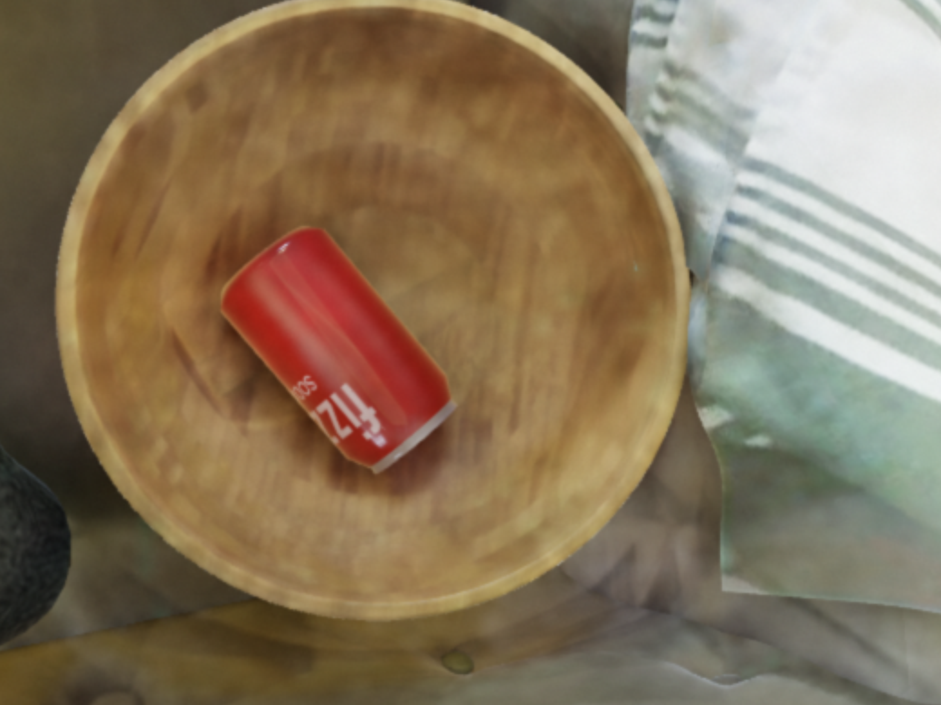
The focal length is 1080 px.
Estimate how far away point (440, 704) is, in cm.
47.6
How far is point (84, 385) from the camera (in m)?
0.449
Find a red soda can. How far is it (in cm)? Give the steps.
Location: (317, 355)
Edge pixels: (259, 254), (419, 442)
Span in pixels = sqrt((419 - 259)^2 + (442 - 254)^2) = 247 px
True span: about 11.9 cm
Depth = focal length * true span / span in pixels = 1080 * 11.9 / 247 = 52.0 cm
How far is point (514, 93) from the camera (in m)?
0.530
